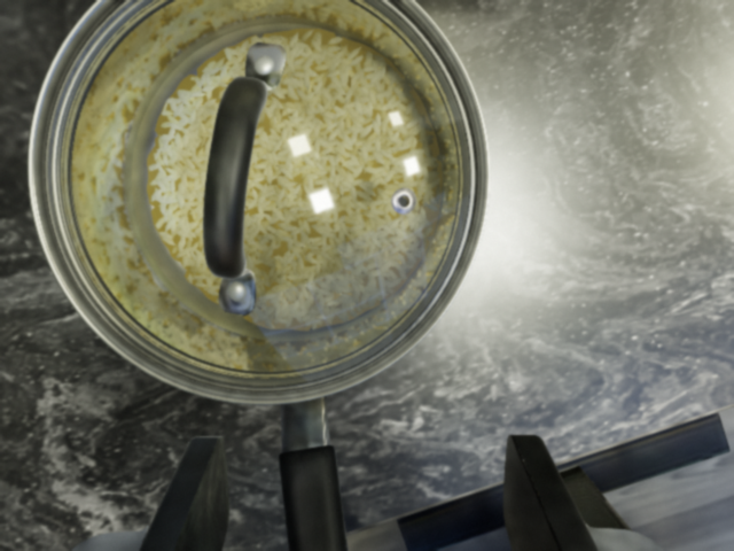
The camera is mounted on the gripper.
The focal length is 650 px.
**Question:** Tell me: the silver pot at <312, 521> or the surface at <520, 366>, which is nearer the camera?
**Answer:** the silver pot at <312, 521>

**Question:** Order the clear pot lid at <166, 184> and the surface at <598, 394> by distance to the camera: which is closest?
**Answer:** the clear pot lid at <166, 184>

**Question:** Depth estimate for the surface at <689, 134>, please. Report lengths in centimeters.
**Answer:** 34.2 centimeters

